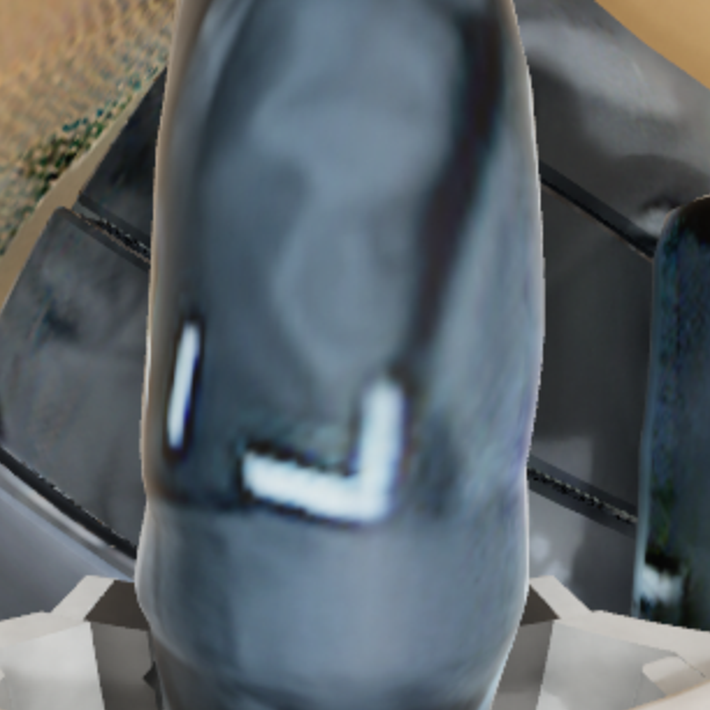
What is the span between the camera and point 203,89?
0.054m

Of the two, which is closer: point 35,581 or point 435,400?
point 435,400

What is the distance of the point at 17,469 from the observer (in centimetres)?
12.3

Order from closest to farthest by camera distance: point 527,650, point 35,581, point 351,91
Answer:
1. point 351,91
2. point 527,650
3. point 35,581

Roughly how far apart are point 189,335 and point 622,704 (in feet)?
0.240

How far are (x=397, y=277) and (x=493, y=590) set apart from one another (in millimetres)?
35

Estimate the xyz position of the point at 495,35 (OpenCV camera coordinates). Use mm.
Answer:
(17, -36, 53)

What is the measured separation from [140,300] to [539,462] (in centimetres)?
10.2

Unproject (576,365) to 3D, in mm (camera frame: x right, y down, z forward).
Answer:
(53, 4, 125)

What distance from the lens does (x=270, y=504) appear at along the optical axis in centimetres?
5.0

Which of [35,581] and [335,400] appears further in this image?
[35,581]

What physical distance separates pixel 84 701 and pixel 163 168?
7.6cm

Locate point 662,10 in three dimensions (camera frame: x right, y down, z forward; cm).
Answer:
(9.3, -9.4, 11.7)

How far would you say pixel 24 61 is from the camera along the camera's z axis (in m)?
0.092

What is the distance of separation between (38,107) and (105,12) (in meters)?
0.030

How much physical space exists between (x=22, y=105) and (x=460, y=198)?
0.111 meters

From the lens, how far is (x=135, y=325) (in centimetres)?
12.0

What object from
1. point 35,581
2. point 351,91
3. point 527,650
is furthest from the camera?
point 35,581

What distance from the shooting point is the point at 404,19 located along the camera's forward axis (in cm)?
4.8

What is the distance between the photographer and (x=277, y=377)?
49mm

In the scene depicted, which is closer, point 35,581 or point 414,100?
point 414,100

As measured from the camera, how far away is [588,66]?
120 mm

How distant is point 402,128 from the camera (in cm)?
4.9
